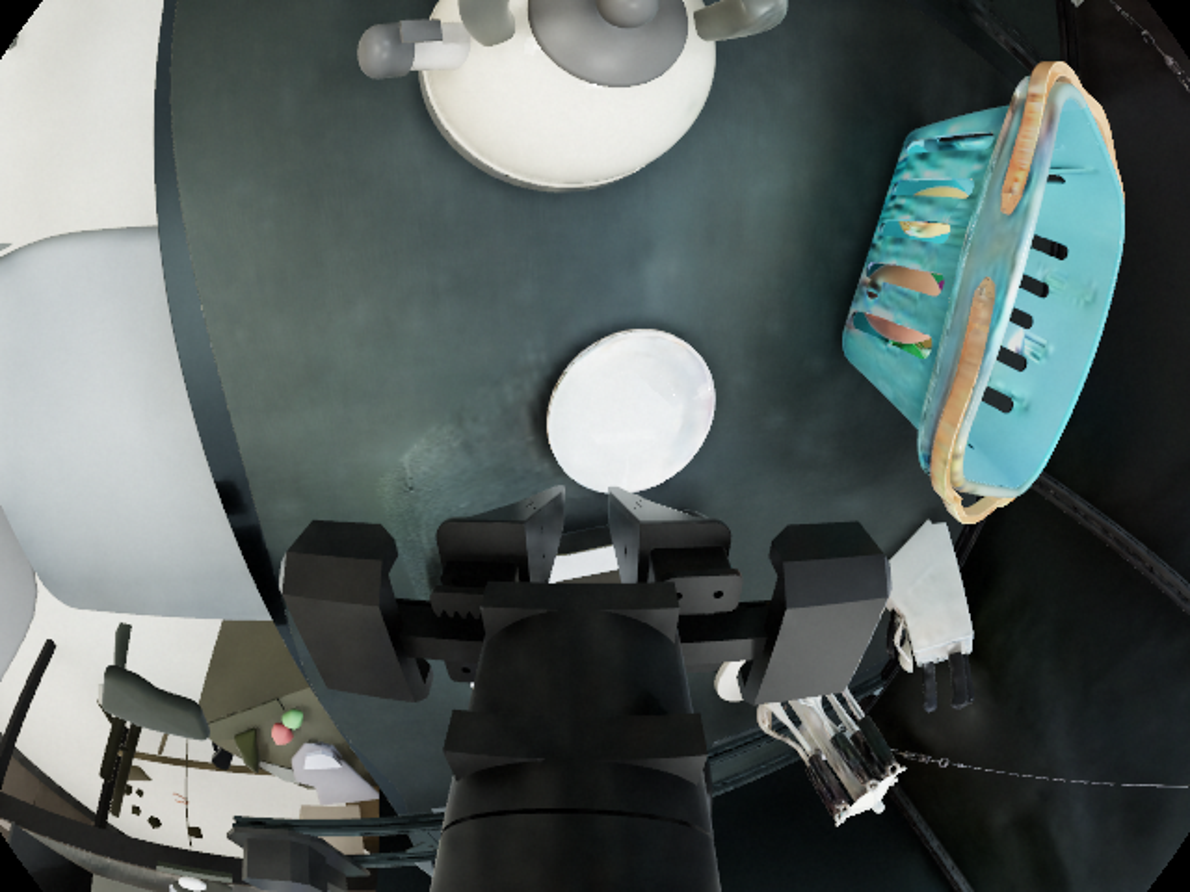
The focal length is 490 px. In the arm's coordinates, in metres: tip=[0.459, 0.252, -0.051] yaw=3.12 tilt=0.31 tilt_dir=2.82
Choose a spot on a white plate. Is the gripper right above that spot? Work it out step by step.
White plate: at (664, 387)
Spot straight below the gripper: (560, 443)
Error right in the picture ~ 0.062 m
Error up in the picture ~ 0.022 m
Picture right, in the arm's axes = (cos(yaw), sin(yaw)) = (cos(3.12), sin(3.12)) = (-1.000, 0.022)
Picture up, in the arm's axes = (-sin(yaw), cos(yaw)) = (-0.022, -1.000)
Move = error right * picture right + error up * picture up = 0.062 * (-1.000, 0.022) + 0.022 * (-0.022, -1.000) = (-0.062, -0.021) m
New position = tip + move = (0.459, 0.252) + (-0.062, -0.021) = (0.397, 0.231) m
Length of the move = sqrt((-0.062)**2 + (-0.021)**2) = 0.065 m
Lined up (within 0.02 m)? 0.065 >= 0.02, so no
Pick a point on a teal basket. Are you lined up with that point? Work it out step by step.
Teal basket: at (1096, 222)
Spot straight below the gripper: (560, 443)
Error right in the picture ~ 0.361 m
Error up in the picture ~ 0.171 m
Picture right, in the arm's axes = (cos(yaw), sin(yaw)) = (cos(3.12), sin(3.12)) = (-1.000, 0.022)
Picture up, in the arm's axes = (-sin(yaw), cos(yaw)) = (-0.022, -1.000)
Move = error right * picture right + error up * picture up = 0.361 * (-1.000, 0.022) + 0.171 * (-0.022, -1.000) = (-0.365, -0.163) m
New position = tip + move = (0.459, 0.252) + (-0.365, -0.163) = (0.094, 0.089) m
Length of the move = sqrt((-0.365)**2 + (-0.163)**2) = 0.400 m
Lined up (within 0.02 m)? 0.400 >= 0.02, so no
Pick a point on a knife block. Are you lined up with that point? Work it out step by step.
Knife block: at (925, 588)
Spot straight below the gripper: (560, 443)
Error right in the picture ~ 0.356 m
Error up in the picture ~ -0.202 m
Picture right, in the arm's axes = (cos(yaw), sin(yaw)) = (cos(3.12), sin(3.12)) = (-1.000, 0.022)
Picture up, in the arm's axes = (-sin(yaw), cos(yaw)) = (-0.022, -1.000)
Move = error right * picture right + error up * picture up = 0.356 * (-1.000, 0.022) + (-0.202) * (-0.022, -1.000) = (-0.352, 0.210) m
New position = tip + move = (0.459, 0.252) + (-0.352, 0.210) = (0.107, 0.462) m
Length of the move = sqrt((-0.352)**2 + 0.210**2) = 0.410 m
Lined up (within 0.02 m)? 0.410 >= 0.02, so no
